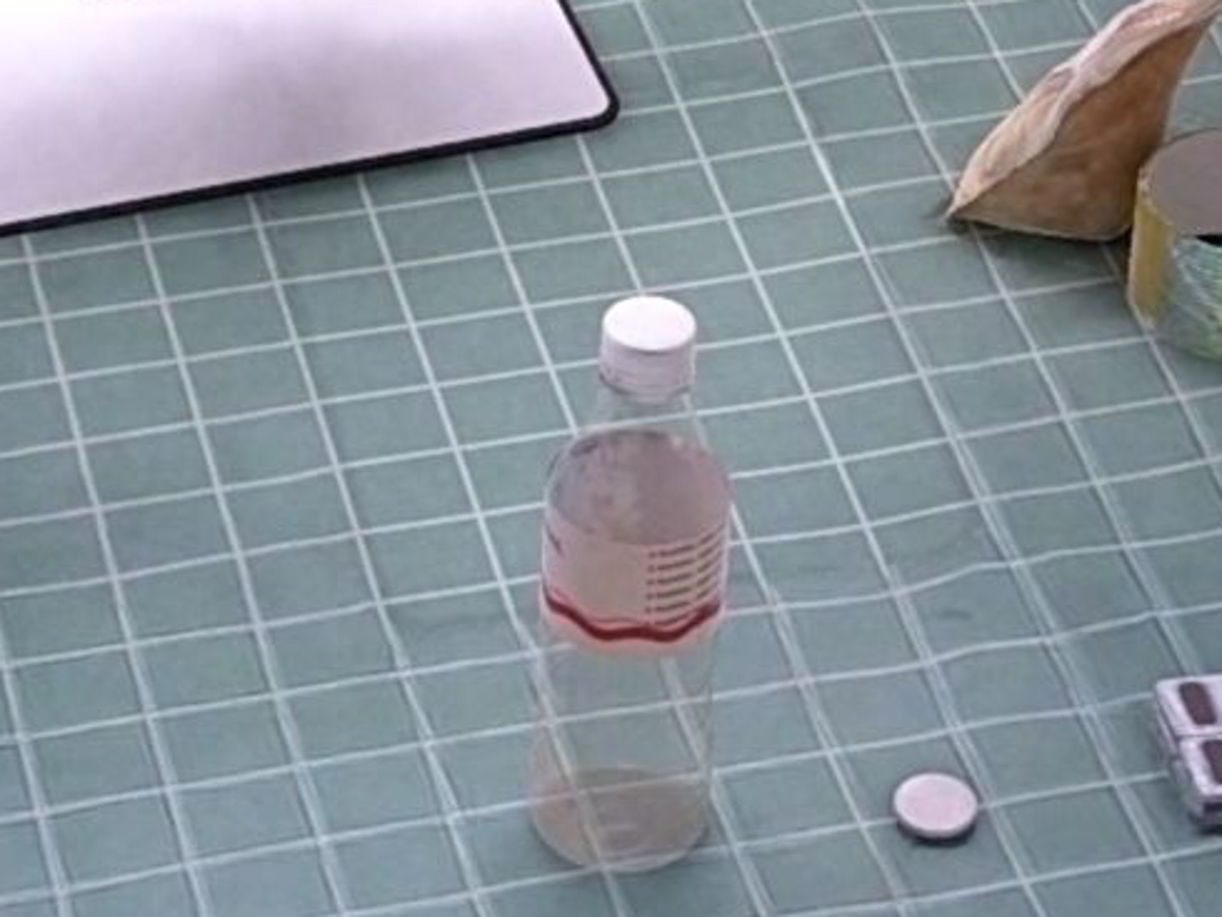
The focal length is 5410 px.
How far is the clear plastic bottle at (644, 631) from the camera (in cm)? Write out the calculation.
Actual size ~ 6.2 cm
Edge pixels: (539, 626), (719, 635)
Apparent size = sqrt((719 - 539)**2 + (635 - 626)**2) = 180 px
Distance = focal length * actual size / apparent size = 5410 * 6.2 / 180 = 186.3 cm
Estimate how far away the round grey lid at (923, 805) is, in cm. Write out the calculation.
Actual size ~ 3.0 cm
Edge pixels: (892, 805), (976, 805)
Apparent size = 976 - 892 = 84 px
Distance = focal length * actual size / apparent size = 5410 * 3.0 / 84 = 193.2 cm
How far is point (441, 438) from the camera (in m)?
2.090
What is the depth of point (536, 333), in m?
2.141
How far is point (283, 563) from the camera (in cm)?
203.3
